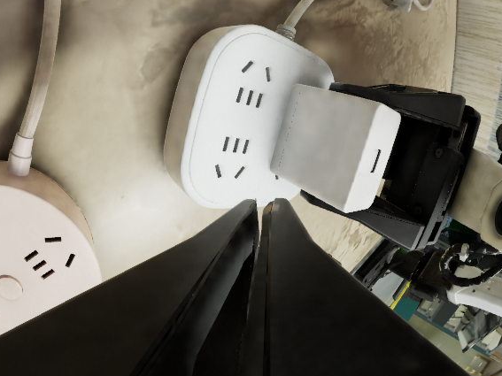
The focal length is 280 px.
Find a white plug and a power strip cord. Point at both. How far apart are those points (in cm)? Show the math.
White plug: pixel (349, 157), depth ≈ 12.2 cm
Power strip cord: pixel (41, 76), depth ≈ 6.9 cm
Gap across the image ≈ 12.5 cm
Depth gap = 12.2 − 6.9 = 5.3 cm
Distance = √(gap across the image² + depth gap²) = √(12.5² + 5.3²) = 13.6 cm
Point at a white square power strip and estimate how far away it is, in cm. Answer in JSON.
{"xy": [264, 65], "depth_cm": 12.8}
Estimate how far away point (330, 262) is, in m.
0.04
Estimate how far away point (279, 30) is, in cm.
13.9
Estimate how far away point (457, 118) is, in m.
0.14
